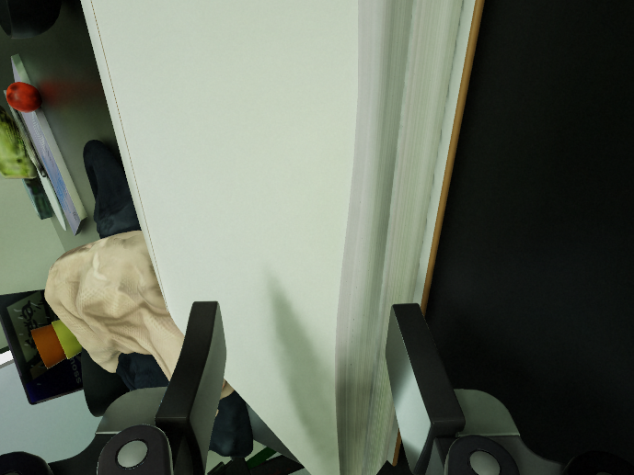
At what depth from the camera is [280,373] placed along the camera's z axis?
0.553 feet

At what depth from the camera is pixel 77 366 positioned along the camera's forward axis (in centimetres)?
89.2

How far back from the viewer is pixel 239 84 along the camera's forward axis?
11.7 cm

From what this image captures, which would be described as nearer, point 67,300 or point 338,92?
point 338,92

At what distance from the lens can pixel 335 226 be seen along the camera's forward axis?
104 millimetres

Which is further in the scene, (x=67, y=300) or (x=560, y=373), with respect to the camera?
(x=67, y=300)

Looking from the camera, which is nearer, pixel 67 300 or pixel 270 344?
pixel 270 344

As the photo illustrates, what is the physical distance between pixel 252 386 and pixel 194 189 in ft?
0.343

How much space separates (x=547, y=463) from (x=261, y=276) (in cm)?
9.7

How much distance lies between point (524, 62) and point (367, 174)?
0.045m

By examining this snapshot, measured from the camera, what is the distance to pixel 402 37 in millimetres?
87

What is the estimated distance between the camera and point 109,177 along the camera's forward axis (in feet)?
1.339

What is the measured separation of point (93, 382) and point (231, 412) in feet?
0.873

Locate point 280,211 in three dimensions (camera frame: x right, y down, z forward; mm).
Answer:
(-11, -8, 122)

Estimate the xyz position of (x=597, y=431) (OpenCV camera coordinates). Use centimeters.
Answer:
(7.7, 5.3, 11.5)

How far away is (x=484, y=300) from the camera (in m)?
0.129

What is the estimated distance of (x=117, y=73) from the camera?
19.1 centimetres
